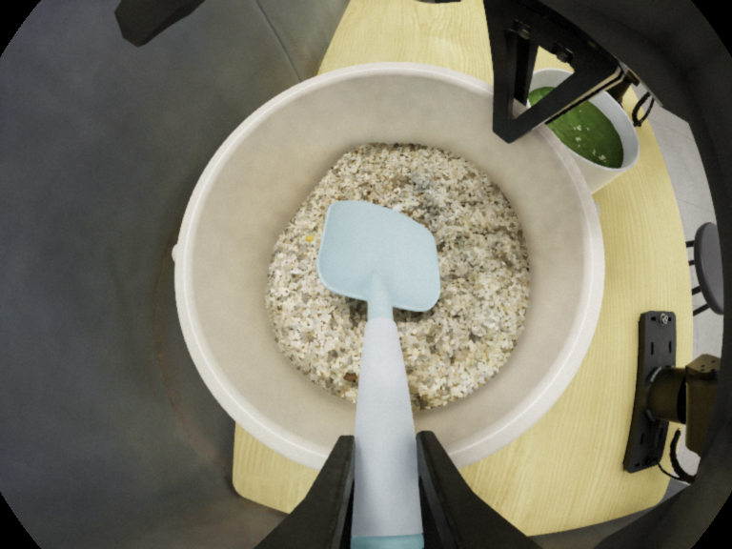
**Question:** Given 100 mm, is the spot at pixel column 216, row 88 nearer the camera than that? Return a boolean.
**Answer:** False

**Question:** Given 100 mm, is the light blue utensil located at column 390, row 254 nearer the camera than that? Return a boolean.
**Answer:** False

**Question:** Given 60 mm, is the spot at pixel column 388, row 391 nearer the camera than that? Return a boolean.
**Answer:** False

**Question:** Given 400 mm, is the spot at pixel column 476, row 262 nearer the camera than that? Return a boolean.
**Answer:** True

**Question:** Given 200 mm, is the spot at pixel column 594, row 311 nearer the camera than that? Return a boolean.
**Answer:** True

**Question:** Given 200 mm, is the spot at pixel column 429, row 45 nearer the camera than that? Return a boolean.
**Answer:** False

